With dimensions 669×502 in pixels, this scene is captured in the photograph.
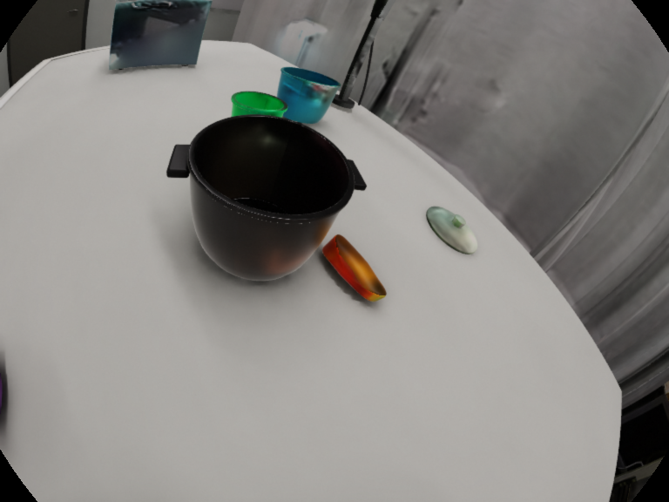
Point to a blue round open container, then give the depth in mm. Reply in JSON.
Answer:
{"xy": [305, 87], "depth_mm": 366}

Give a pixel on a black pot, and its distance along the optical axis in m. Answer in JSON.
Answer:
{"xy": [263, 183], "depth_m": 0.245}

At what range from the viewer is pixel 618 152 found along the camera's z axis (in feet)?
1.00

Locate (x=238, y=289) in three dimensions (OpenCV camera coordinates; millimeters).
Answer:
(-70, 28, 186)

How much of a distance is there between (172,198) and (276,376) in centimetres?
18.5

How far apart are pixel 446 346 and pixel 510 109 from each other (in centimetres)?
56.7

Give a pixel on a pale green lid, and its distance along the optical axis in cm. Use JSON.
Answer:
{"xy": [456, 230], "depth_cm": 33.7}

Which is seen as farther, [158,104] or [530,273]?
[530,273]

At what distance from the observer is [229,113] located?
0.37 m

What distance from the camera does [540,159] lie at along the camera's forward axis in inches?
18.21

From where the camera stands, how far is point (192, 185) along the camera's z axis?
0.14m

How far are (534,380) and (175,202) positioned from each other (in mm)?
422

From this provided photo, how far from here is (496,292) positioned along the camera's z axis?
0.30 meters

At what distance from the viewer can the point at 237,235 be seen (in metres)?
0.14

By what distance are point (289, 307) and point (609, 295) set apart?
31.07 inches

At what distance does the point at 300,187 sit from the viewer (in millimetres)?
239

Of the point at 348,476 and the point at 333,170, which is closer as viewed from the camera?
the point at 348,476

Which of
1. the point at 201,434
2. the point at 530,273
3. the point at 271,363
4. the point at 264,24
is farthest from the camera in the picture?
the point at 264,24

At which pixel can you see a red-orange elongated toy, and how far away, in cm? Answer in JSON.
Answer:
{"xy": [338, 254], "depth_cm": 21.6}

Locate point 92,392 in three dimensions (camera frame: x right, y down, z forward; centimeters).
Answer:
(-14.4, 8.4, 9.7)

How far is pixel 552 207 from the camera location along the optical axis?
462 millimetres
